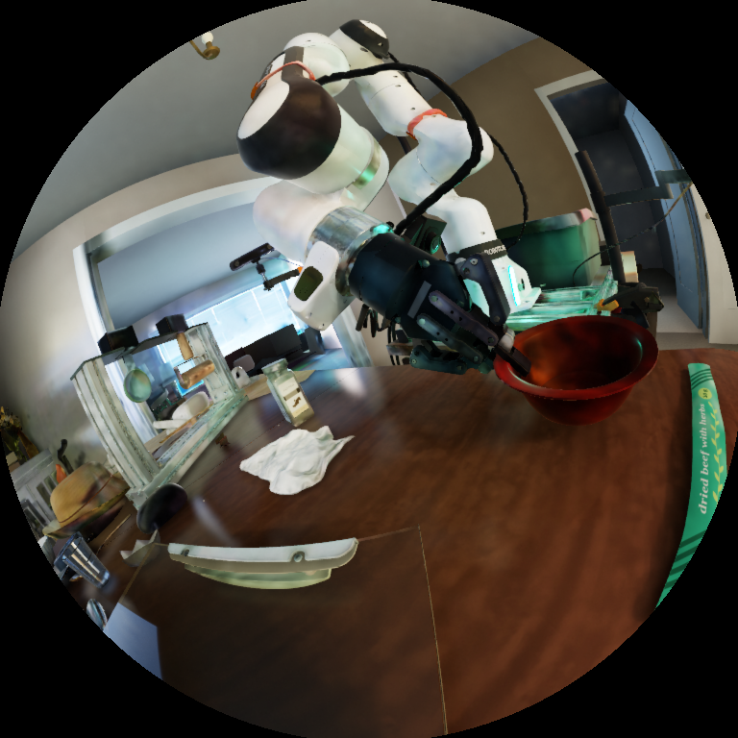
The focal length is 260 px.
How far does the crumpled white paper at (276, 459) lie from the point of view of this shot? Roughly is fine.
about 30 cm
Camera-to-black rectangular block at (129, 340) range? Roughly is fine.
about 35 cm
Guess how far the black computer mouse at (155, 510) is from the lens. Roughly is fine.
about 23 cm
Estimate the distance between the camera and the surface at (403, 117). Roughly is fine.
about 32 cm
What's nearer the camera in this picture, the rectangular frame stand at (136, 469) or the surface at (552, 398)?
the surface at (552, 398)
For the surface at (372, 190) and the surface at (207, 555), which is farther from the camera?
the surface at (372, 190)
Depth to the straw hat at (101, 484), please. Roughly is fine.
about 28 cm
